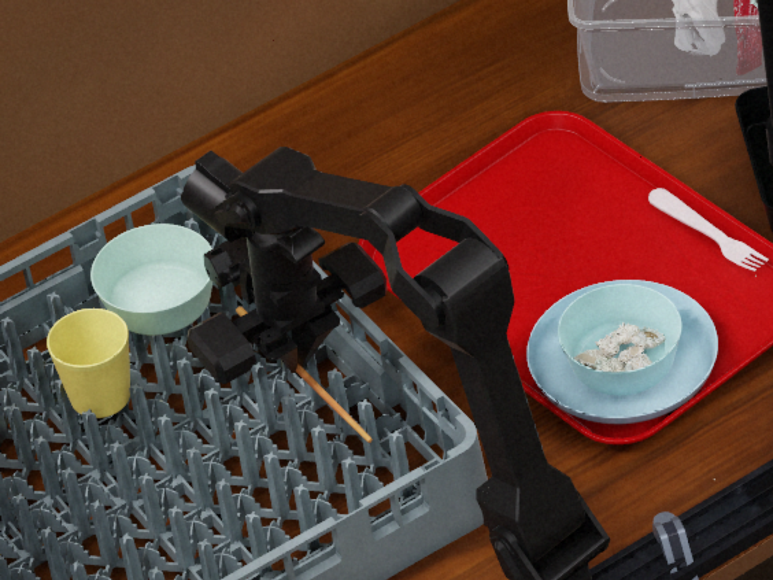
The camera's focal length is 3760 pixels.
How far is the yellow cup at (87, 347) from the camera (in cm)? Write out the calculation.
Physical size: about 9.5 cm
Edges: (86, 308), (91, 409)
Size in pixels = sqrt((91 - 86)^2 + (409 - 308)^2) = 101 px
Depth = focal length * physical size / size in pixels = 3760 * 9.5 / 101 = 353.7 cm
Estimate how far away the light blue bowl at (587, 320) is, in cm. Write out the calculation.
Physical size: about 11.5 cm
Edges: (559, 340), (678, 340)
Size in pixels = 678 - 559 = 119 px
Depth = focal length * physical size / size in pixels = 3760 * 11.5 / 119 = 363.4 cm
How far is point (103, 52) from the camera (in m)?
3.77
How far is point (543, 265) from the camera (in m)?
3.74
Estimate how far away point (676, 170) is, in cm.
382.2
